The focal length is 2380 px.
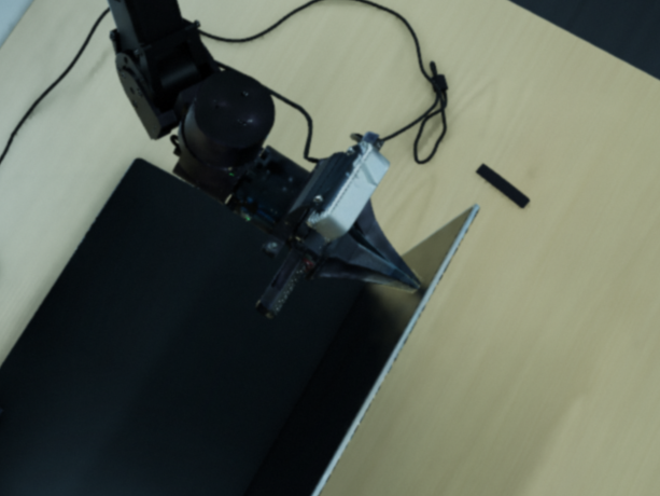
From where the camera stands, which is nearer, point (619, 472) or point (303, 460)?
point (303, 460)

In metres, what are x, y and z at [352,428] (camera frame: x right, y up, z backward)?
(0.016, -0.130, -1.717)

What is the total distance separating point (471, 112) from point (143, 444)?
43.1 cm

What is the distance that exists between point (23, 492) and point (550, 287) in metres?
0.486

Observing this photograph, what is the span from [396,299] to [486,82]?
13.41 inches

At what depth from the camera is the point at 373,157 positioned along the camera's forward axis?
1.723 metres

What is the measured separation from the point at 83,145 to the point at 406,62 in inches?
11.77

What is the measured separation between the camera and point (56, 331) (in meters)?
1.951

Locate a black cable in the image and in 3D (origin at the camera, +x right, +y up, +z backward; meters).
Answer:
[436,83], at (0.094, 0.145, -2.101)

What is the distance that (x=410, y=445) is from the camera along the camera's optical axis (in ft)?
6.454

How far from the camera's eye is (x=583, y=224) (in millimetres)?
2072

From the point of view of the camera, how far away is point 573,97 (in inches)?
83.57

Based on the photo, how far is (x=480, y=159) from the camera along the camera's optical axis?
2085mm

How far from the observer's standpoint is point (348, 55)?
2111 mm

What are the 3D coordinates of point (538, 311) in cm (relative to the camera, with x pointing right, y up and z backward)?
(17.8, -5.4, -203.2)

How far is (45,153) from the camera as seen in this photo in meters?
2.033
